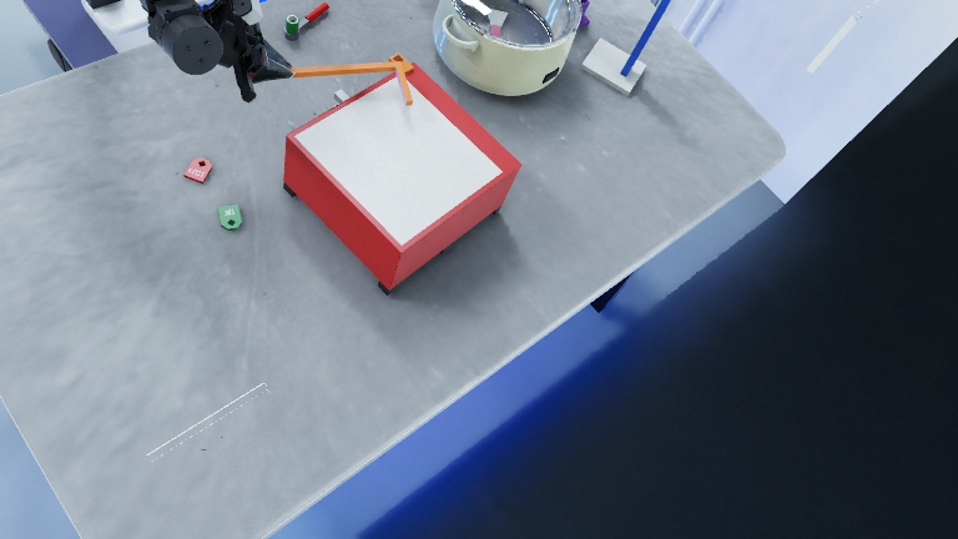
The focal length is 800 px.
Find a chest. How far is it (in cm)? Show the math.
Pixel: (368, 185)
Opposite edges: (335, 106), (460, 236)
Size in the image = sqrt((460 - 335)**2 + (236 - 106)**2) = 180 px
Actual size ~ 26.5 cm
Depth = focal length * actual size / size in the image = 800 * 26.5 / 180 = 117.8 cm
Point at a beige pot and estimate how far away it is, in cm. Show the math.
Pixel: (537, 70)
Opposite edges: (434, 39), (563, 65)
Size in the image = sqrt((563 - 434)**2 + (65 - 39)**2) = 132 px
Actual size ~ 23.2 cm
Depth = focal length * actual size / size in the image = 800 * 23.2 / 132 = 140.6 cm
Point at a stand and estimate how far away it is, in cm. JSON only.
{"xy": [619, 75], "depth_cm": 152.7}
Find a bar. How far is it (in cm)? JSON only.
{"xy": [339, 71], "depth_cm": 116.5}
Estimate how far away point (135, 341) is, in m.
1.07
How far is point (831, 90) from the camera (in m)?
2.23
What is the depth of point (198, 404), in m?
1.05
